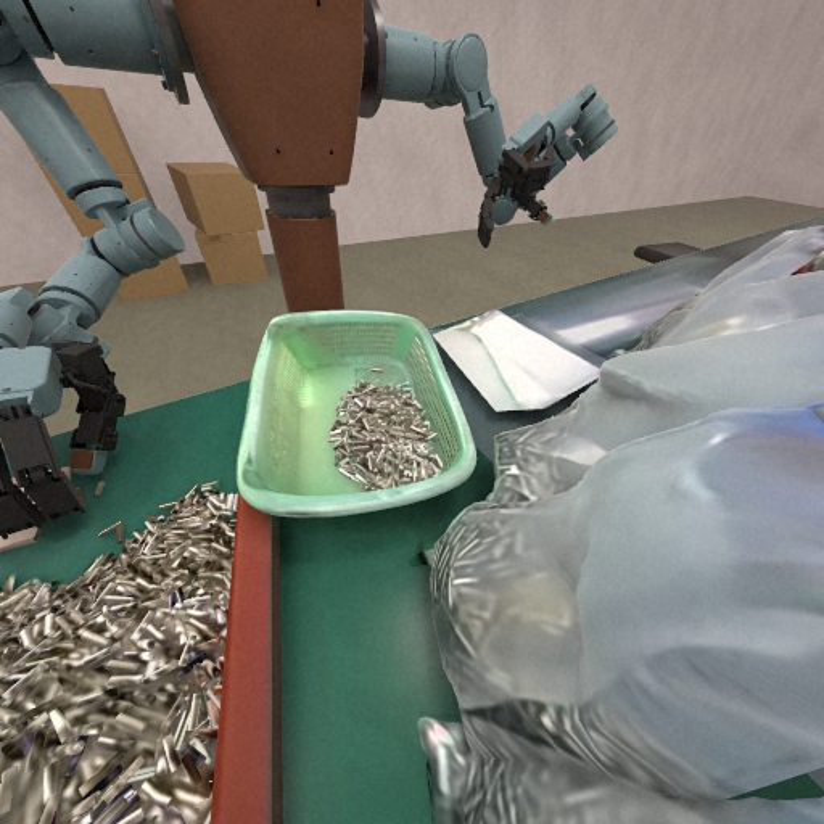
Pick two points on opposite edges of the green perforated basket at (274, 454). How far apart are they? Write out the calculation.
True size ≈ 21.9 cm
Edge pixels: (246, 413), (463, 413)
Apparent size = 463 - 246 = 217 px
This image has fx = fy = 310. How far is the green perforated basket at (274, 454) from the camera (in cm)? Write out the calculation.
Distance from the camera = focal length · true size / apparent size = 310 · 21.9 / 217 = 31.3 cm
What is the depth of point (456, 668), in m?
0.198
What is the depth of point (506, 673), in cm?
17.8
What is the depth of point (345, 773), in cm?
19.1
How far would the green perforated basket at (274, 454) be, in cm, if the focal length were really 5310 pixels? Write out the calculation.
Distance from the camera = focal length · true size / apparent size = 5310 · 21.9 / 217 = 535.9 cm
